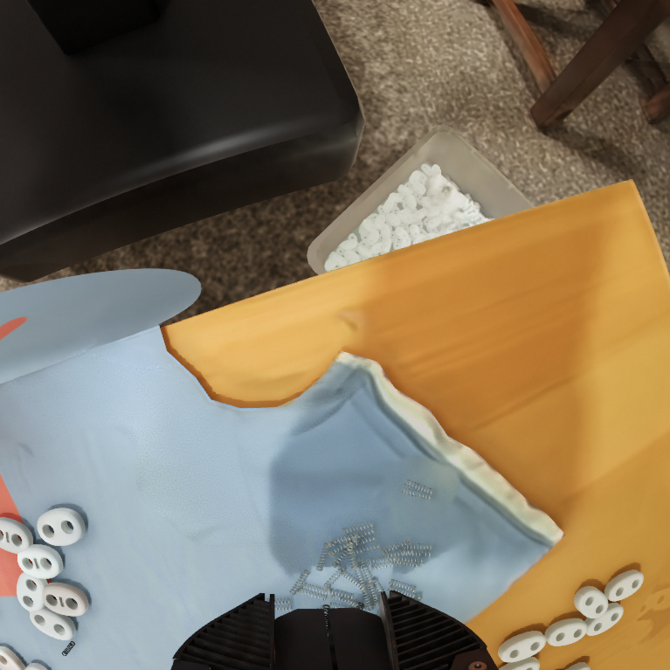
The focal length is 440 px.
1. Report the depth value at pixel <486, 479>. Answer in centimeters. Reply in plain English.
From the lens, pixel <486, 479> is about 15.5 centimeters away.
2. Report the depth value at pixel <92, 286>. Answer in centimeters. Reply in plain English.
From the lens, pixel <92, 286> is about 25.6 centimeters away.
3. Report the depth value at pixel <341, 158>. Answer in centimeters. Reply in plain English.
From the lens, pixel <341, 158> is about 53.5 centimeters away.
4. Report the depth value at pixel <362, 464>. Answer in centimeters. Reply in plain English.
From the lens, pixel <362, 464> is about 15.3 centimeters away.
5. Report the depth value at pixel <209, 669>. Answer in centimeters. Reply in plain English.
From the lens, pixel <209, 669> is about 8.0 centimeters away.
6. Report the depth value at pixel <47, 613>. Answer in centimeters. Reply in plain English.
From the lens, pixel <47, 613> is about 13.3 centimeters away.
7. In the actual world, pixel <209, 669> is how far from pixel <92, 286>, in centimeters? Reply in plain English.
The direct distance between pixel <209, 669> and pixel <92, 286> works out to 24.5 centimeters.
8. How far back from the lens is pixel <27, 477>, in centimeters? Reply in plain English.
In this image, the depth of pixel <27, 477> is roughly 14.2 centimeters.
